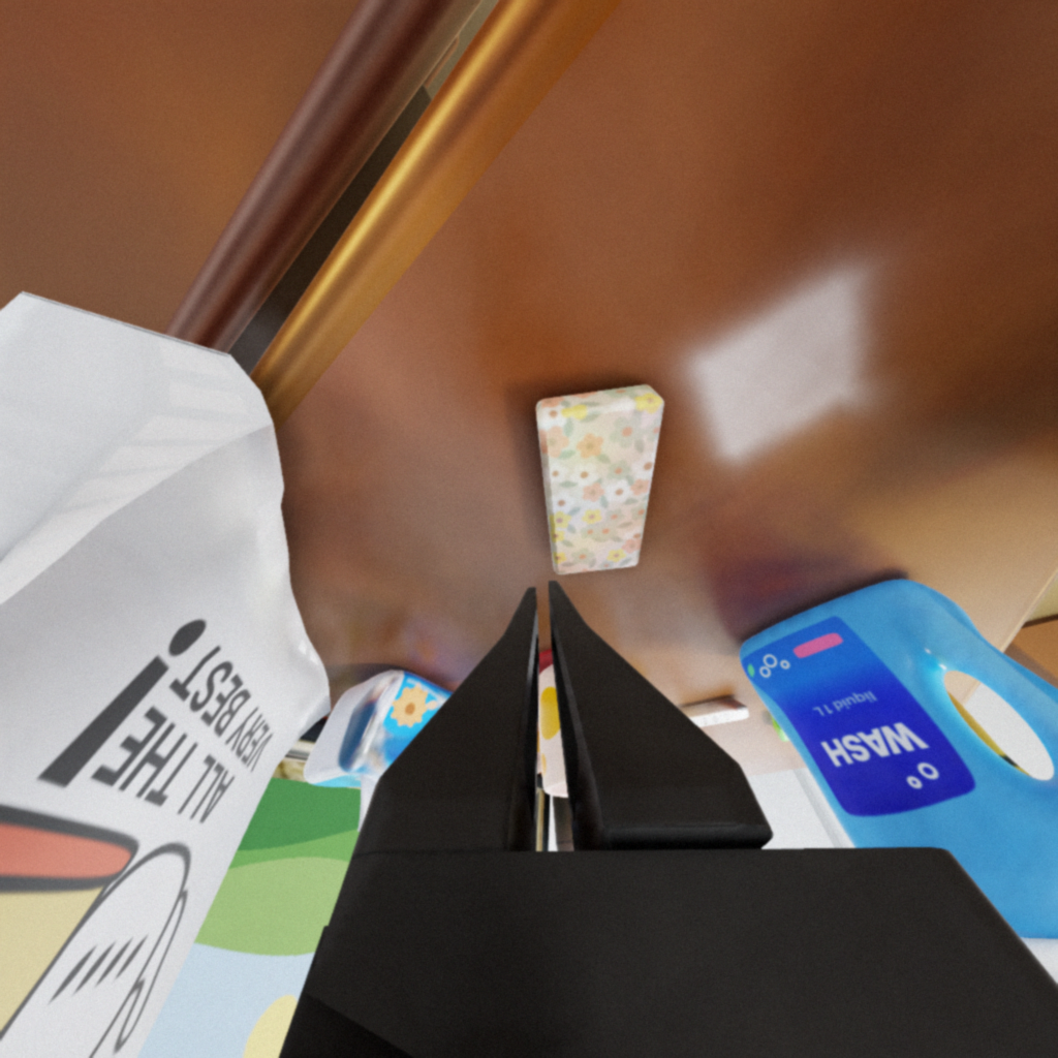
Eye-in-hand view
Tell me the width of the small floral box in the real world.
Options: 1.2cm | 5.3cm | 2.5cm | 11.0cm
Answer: 5.3cm
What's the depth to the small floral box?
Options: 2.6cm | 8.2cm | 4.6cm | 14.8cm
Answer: 14.8cm
